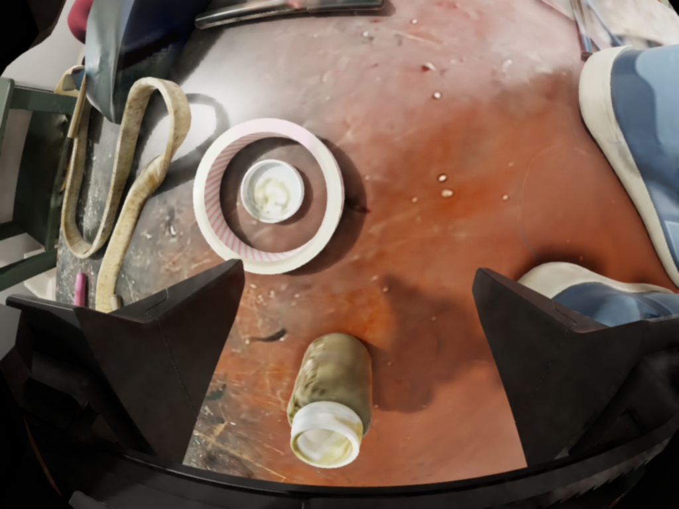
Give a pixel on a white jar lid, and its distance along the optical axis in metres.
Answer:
[264, 185], 0.198 metres

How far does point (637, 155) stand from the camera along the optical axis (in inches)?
5.06

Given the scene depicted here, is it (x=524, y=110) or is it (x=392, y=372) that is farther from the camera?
(x=392, y=372)

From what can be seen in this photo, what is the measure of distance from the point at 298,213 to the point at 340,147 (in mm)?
50

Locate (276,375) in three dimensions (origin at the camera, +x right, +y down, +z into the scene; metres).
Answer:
(-0.049, 0.094, 0.232)

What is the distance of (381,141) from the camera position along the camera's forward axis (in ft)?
0.616

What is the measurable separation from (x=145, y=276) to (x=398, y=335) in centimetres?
20.2

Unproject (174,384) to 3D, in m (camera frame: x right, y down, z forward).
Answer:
(-0.042, 0.033, 0.068)

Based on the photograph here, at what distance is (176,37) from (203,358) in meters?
0.215

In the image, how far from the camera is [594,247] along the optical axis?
0.193 meters

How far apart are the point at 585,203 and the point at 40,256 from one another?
1915mm

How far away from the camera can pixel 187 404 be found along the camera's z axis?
7.4 cm

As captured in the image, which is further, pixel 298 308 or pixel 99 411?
pixel 298 308

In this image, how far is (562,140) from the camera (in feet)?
0.580

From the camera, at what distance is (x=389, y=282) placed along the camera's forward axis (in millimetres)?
208

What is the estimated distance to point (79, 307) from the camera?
40mm

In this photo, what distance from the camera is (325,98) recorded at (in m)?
0.184

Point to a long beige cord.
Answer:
(113,254)

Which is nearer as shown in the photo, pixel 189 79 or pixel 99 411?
pixel 99 411

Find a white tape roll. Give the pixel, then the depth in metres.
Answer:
(205, 189), 0.181 metres
